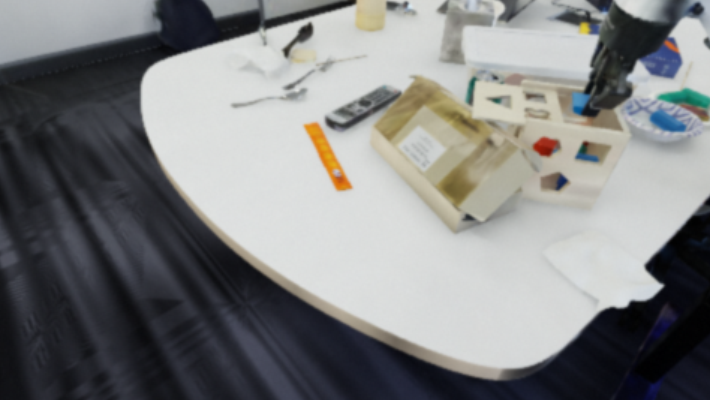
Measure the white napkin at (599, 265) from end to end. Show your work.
Actual span ≈ 11.1 cm
Edges: (572, 236), (631, 299)
Span in the image = √((631 - 572)² + (299 - 236)²) = 86 px
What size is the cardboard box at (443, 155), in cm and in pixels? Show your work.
Actual span ≈ 27.8 cm
Edges: (383, 112), (517, 208)
Span in the image = √((517 - 383)² + (208 - 112)²) = 165 px
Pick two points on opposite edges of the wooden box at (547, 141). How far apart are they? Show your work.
Actual span ≈ 19.5 cm
Edges: (536, 200), (558, 84)
Span in the image = √((558 - 536)² + (200 - 84)²) = 118 px
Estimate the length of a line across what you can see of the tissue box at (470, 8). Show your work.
Actual span ≈ 11.5 cm
Edges: (448, 5), (494, 12)
Span in the image = √((494 - 448)² + (12 - 5)²) = 47 px
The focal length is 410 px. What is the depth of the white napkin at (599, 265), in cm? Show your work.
Distance = focal length · actual span / span in the image = 410 · 11.1 / 86 = 52.9 cm
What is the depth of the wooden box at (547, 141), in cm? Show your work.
Distance = focal length · actual span / span in the image = 410 · 19.5 / 118 = 67.8 cm
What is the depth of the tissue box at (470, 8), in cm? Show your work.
Distance = focal length · actual span / span in the image = 410 · 11.5 / 47 = 100.3 cm
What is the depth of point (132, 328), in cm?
130.0
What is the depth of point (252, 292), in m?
1.41
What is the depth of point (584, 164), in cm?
60.6
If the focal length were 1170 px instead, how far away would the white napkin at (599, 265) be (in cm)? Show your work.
Distance = focal length · actual span / span in the image = 1170 · 11.1 / 86 = 151.0 cm
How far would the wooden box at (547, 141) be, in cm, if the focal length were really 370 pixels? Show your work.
Distance = focal length · actual span / span in the image = 370 · 19.5 / 118 = 61.1 cm
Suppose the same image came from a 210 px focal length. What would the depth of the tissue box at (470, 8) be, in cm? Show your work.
Distance = focal length · actual span / span in the image = 210 · 11.5 / 47 = 51.4 cm
